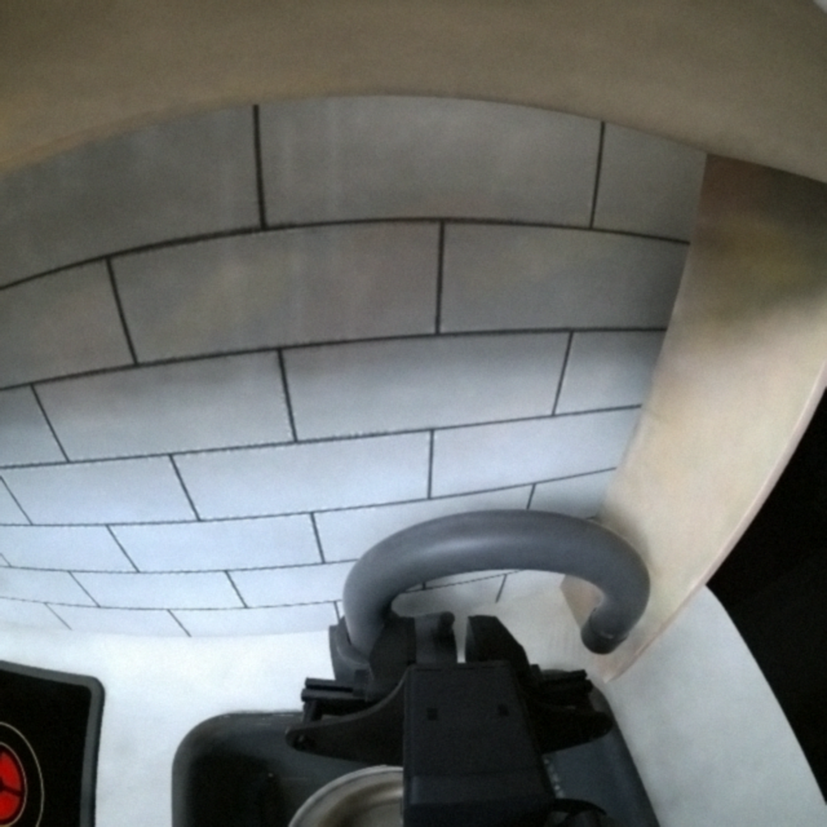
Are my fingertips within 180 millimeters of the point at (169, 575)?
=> Yes
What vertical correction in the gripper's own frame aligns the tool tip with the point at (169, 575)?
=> Up: 10 millimeters
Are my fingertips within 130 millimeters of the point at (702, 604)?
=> No
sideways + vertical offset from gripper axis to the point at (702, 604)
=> Right: 192 millimeters; down: 48 millimeters
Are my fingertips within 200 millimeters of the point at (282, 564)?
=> Yes
